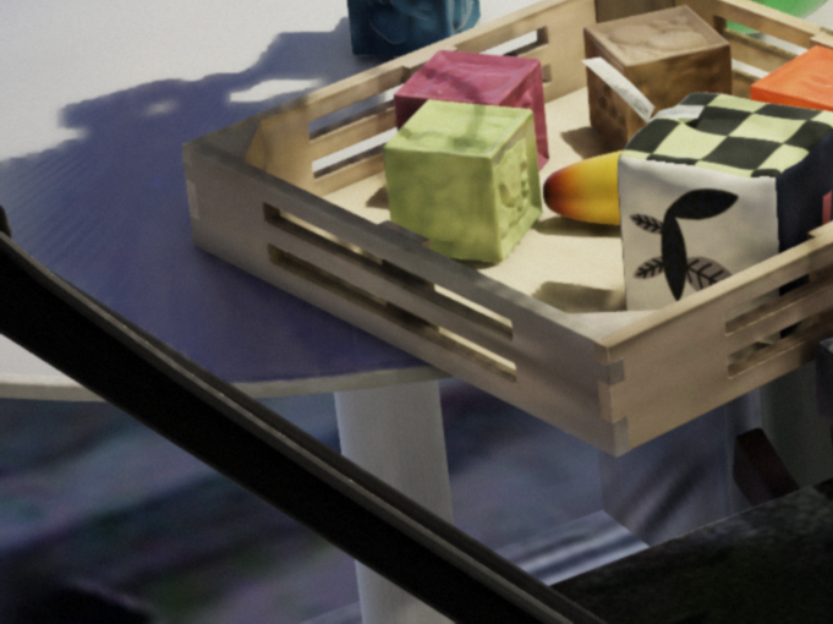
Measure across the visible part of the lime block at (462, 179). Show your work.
Physical size ≈ 7.4 cm
Edge pixels: (455, 258), (470, 104)
Size in pixels = √((470 − 455)² + (258 − 104)²) = 155 px
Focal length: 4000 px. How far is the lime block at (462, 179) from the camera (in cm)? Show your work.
Distance from the camera = focal length × physical size ÷ size in pixels = 4000 × 7.4 ÷ 155 = 191.0 cm
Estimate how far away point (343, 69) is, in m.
2.024
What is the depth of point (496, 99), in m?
1.838
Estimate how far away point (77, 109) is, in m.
2.002
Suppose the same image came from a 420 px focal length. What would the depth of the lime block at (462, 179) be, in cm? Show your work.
Distance from the camera = focal length × physical size ÷ size in pixels = 420 × 7.4 ÷ 155 = 20.1 cm
